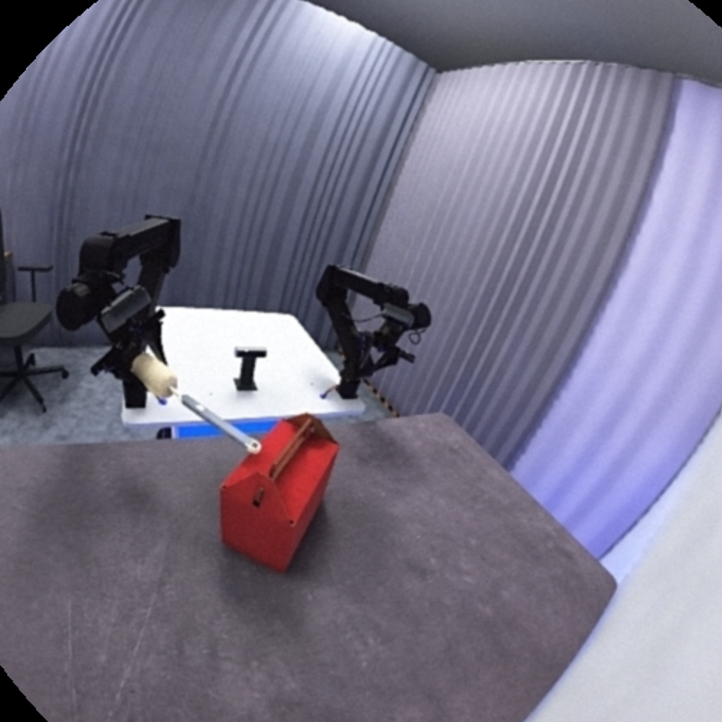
Give the 3D distance separating the surface at 284,395 and the brush seen at 154,382. Report lengths in cm. Leave out the unit.
46.3
Give the 3D distance separating the box seen at 290,492 and the surface at 288,373. Report lengths in cm. Leave out the unit.
61.9
Give the 3D distance separating the surface at 473,624 and the surface at 590,333. Report lengths in cm. Leave out the unit.
139.2
Give the 3D distance separating the surface at 137,394 and the surface at 714,401. Report lengths in cm. Leave out the unit.
193.2
